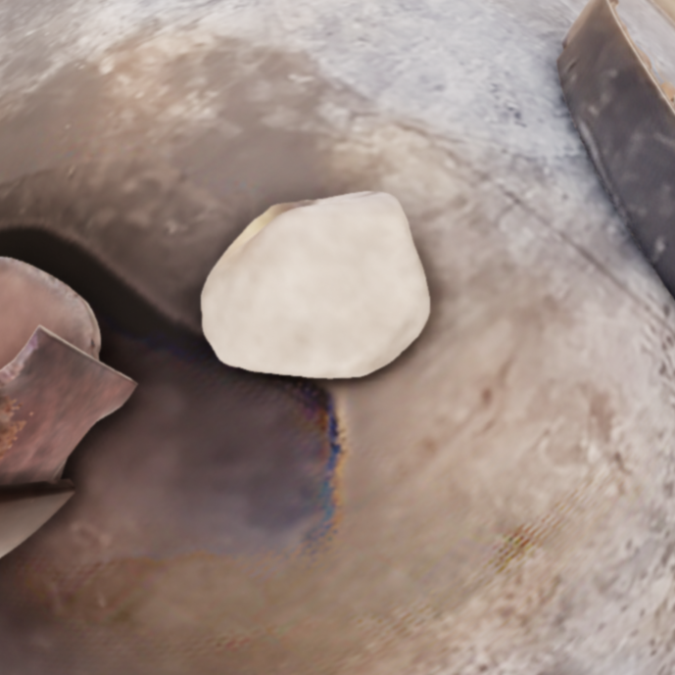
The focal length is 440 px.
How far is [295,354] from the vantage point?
79 mm

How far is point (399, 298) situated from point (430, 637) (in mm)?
70

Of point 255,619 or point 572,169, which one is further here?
point 572,169

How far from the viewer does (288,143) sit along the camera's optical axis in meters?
0.10

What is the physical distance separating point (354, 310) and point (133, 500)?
2.22 inches

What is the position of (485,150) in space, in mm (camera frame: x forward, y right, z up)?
(111, 41, 53)

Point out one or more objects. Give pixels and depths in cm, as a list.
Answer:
- rusty brown brake shoe (3,458): 4.6 cm

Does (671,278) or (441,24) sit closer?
(671,278)

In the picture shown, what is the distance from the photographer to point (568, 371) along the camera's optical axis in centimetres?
9.5

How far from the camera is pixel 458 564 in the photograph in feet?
0.26

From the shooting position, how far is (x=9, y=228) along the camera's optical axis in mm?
86

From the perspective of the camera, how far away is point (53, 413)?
5.4 cm

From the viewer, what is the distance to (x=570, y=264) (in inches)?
4.10

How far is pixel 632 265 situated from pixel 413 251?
77 mm

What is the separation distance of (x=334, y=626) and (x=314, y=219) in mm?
77

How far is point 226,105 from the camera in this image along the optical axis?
103 millimetres

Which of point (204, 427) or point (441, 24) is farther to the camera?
point (441, 24)

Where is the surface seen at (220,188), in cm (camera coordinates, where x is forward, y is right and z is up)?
(9.6, -2.8, 3.4)
